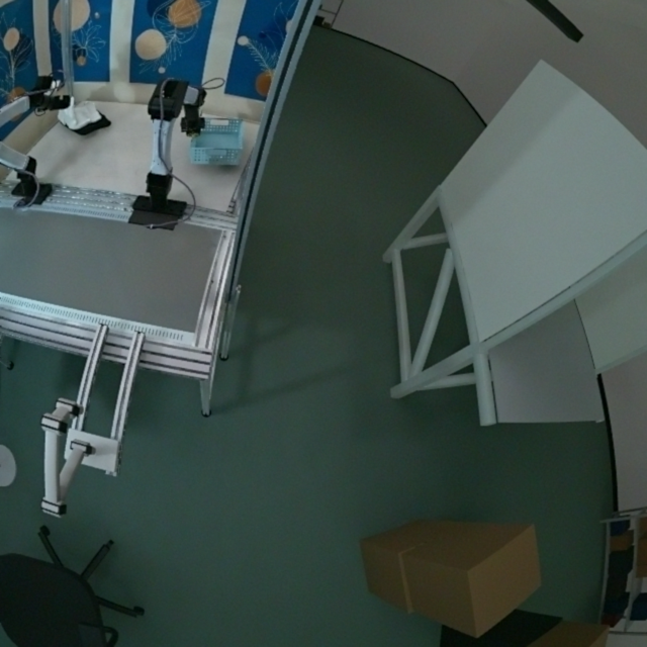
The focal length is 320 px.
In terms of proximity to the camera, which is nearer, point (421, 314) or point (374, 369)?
point (374, 369)

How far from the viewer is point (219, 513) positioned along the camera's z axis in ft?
4.266

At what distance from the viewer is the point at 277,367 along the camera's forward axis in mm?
1739

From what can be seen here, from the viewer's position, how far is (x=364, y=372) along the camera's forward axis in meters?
1.910

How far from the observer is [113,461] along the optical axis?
60.1 centimetres

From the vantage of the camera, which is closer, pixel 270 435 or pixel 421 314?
pixel 270 435

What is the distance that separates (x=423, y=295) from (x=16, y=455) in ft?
9.340

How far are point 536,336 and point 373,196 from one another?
1894 millimetres

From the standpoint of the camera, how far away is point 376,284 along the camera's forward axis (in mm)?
2255

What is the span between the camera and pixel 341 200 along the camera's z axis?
8.357 feet

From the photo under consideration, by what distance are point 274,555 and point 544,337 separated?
5.965 feet

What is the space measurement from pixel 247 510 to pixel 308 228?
1865mm

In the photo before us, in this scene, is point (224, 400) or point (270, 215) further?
point (270, 215)

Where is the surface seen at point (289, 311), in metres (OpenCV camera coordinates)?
(-0.203, -0.070, 1.918)

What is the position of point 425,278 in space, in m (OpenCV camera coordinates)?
(0.815, -0.361, 2.471)

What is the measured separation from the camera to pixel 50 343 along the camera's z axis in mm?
689

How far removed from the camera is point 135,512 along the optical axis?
1.154 m

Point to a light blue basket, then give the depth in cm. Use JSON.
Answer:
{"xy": [213, 140], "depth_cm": 122.4}
